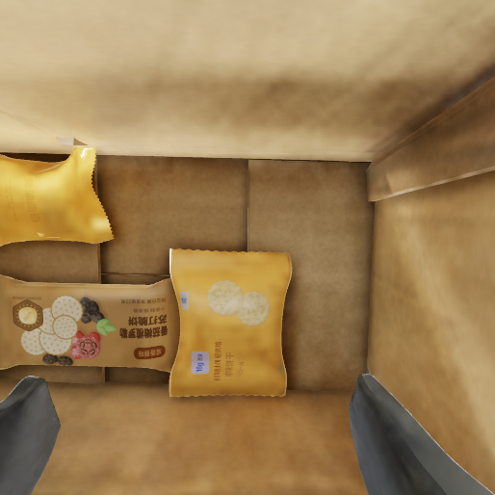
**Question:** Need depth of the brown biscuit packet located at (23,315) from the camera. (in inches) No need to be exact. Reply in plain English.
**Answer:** About 8 inches.

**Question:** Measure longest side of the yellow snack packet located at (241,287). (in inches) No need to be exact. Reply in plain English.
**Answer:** Maybe 4 inches.

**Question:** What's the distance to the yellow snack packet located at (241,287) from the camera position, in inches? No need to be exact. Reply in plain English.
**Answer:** Estimated at 8 inches.

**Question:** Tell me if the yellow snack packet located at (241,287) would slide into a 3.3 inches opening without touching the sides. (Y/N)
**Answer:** Y

